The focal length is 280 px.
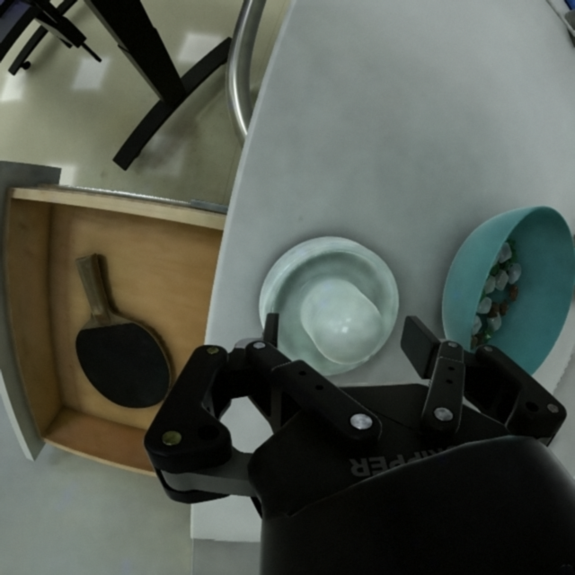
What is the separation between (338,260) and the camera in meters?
0.192

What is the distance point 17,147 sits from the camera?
0.732 m

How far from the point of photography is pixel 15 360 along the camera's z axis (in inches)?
9.82

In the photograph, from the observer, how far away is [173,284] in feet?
1.149

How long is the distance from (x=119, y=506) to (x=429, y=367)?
1.638 feet

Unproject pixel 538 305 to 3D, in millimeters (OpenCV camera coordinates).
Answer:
(272, 20, 220)

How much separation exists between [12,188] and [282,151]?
12.21 inches

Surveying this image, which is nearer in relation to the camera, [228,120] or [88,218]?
[88,218]

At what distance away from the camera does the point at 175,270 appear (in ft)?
1.134

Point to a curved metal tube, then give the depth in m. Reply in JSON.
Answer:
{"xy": [237, 79], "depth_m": 0.217}

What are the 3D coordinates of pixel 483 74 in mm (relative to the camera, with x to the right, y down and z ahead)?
(192, -209, 171)

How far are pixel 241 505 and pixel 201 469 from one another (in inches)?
12.15

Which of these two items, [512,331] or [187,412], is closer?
[187,412]

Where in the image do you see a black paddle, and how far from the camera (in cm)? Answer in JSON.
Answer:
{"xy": [119, 371], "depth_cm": 35.8}

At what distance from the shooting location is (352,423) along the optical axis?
0.065 meters

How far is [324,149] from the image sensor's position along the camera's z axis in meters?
0.178

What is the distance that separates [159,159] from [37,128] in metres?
0.666

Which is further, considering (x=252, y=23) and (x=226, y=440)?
(x=252, y=23)

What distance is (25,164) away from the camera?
0.708 ft
